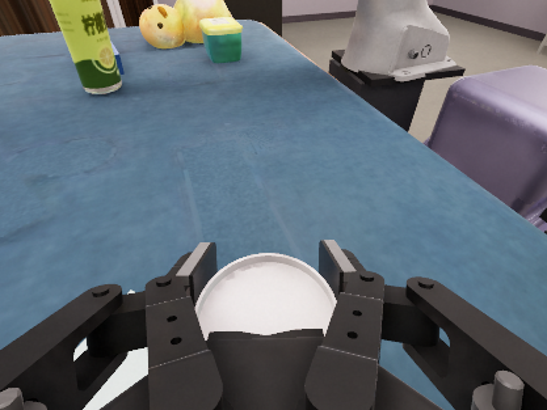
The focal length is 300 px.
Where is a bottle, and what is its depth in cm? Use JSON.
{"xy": [64, 0], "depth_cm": 40.1}
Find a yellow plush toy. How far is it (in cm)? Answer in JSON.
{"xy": [163, 33], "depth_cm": 65.4}
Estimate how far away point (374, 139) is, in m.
0.403
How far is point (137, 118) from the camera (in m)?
0.439
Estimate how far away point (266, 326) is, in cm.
11.1
